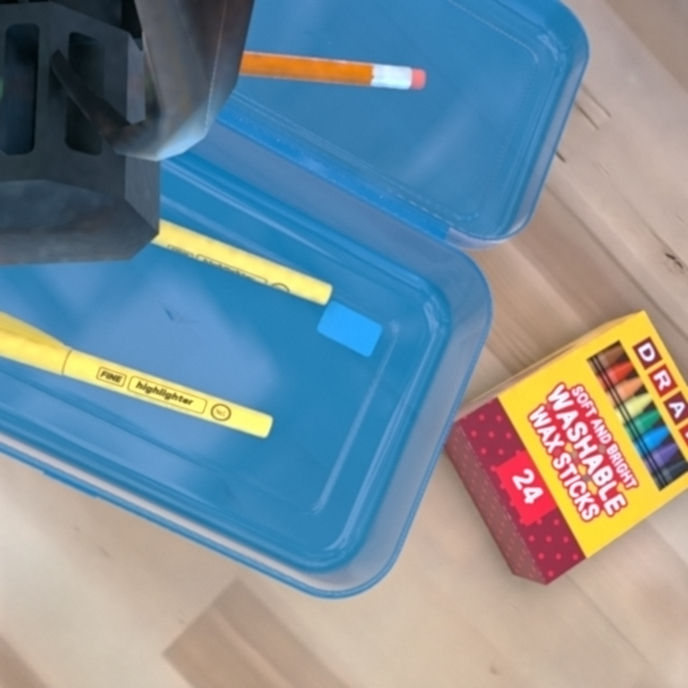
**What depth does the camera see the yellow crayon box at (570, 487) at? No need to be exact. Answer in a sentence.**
I'd say 27 centimetres.

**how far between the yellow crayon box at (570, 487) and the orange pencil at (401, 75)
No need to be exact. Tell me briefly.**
Close to 16 centimetres.

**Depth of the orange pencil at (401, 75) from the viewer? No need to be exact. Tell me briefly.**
Approximately 24 centimetres.

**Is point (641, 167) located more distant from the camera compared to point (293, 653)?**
Yes.

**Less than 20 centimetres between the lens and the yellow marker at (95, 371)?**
No.

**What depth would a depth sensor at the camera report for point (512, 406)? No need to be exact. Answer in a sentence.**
I'd estimate 27 centimetres.

